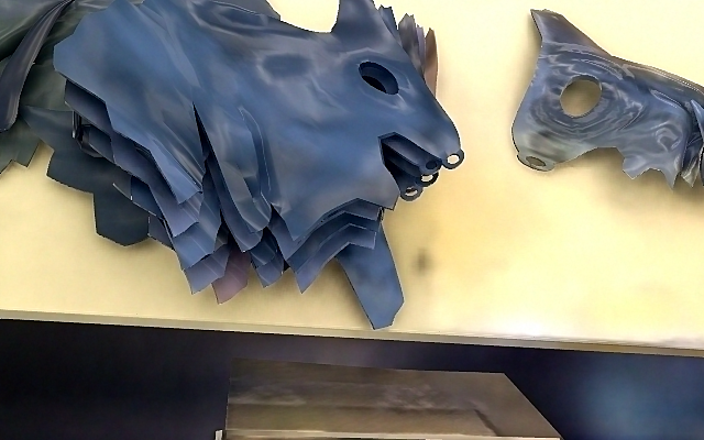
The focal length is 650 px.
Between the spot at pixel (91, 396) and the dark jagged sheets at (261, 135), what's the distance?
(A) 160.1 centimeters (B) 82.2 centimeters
B

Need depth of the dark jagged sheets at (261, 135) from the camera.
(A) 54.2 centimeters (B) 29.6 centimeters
B

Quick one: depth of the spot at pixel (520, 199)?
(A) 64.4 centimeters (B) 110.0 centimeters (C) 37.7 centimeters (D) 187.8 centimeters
C

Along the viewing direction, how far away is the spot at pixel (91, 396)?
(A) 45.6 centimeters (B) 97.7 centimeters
B

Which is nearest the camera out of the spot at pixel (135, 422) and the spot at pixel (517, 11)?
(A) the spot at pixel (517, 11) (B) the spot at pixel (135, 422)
A

